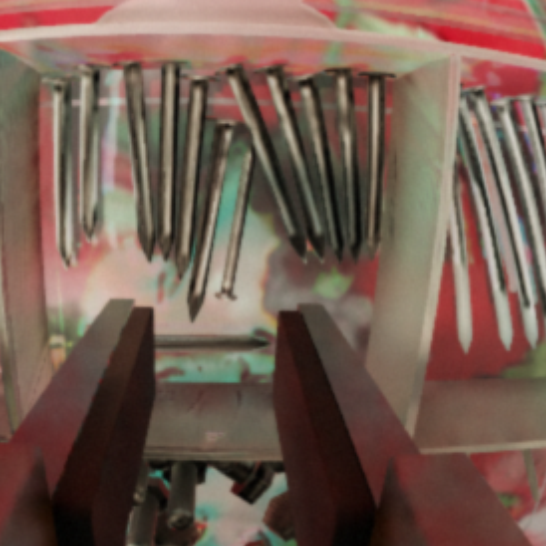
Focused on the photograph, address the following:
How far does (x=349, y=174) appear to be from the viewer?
11.7cm

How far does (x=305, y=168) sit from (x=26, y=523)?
0.096 m

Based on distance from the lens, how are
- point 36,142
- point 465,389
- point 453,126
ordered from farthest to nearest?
1. point 465,389
2. point 36,142
3. point 453,126

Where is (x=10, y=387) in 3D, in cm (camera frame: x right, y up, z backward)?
(-4.7, -2.1, -9.3)

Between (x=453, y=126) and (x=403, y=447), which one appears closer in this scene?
(x=403, y=447)

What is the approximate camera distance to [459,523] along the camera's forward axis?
3.0cm

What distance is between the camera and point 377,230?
0.121 m

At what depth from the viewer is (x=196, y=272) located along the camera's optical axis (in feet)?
0.393

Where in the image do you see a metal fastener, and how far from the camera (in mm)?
(202, 250), 118 mm

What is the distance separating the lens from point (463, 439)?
11.0 centimetres

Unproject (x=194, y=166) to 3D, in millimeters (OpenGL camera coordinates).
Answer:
(-16, 22, -113)

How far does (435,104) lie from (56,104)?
0.073 meters

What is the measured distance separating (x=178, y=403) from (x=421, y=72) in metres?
0.085

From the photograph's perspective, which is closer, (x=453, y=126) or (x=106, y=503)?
(x=106, y=503)

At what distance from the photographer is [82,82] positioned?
0.347ft

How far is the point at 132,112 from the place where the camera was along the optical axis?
4.27 inches

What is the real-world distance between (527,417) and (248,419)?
0.212 feet

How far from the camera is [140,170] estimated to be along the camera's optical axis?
0.112 metres
